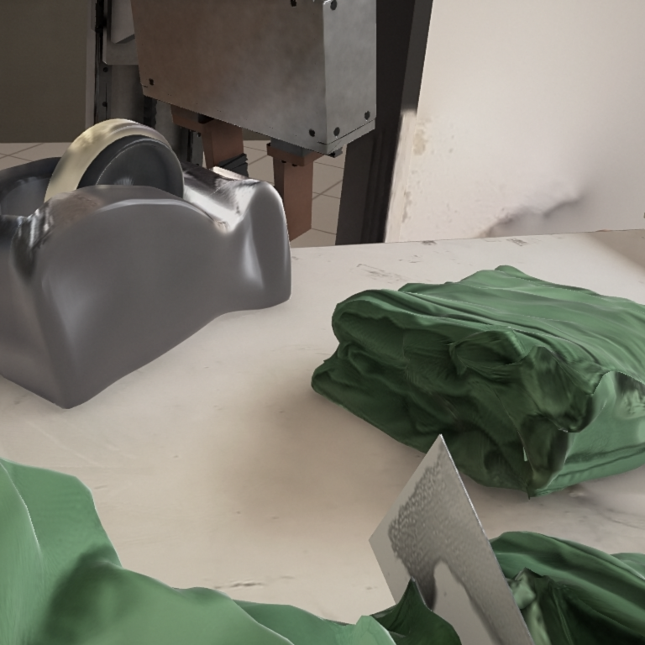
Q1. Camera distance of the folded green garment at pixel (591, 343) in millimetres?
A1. 502

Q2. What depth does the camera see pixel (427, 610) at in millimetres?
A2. 309

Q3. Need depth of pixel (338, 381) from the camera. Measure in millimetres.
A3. 548

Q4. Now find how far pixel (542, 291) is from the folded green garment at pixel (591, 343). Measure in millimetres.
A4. 101

